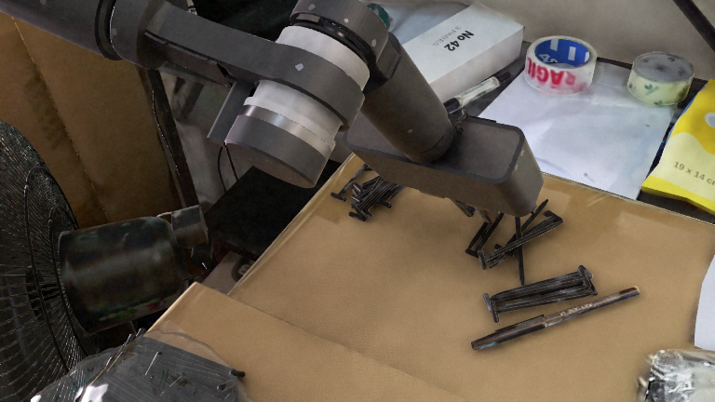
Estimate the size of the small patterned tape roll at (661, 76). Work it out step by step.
Physical size ≈ 7.8 cm
Edges: (631, 70), (689, 85)
Apparent size = √((689 - 631)² + (85 - 70)²) = 60 px
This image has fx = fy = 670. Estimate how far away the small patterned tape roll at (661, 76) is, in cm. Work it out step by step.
Depth = focal length × physical size / apparent size = 670 × 7.8 / 60 = 87.1 cm
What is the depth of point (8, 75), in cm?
130.5
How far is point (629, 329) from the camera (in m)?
0.544
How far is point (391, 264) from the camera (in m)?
0.617
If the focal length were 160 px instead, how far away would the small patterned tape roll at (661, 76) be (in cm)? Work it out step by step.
Depth = focal length × physical size / apparent size = 160 × 7.8 / 60 = 20.8 cm
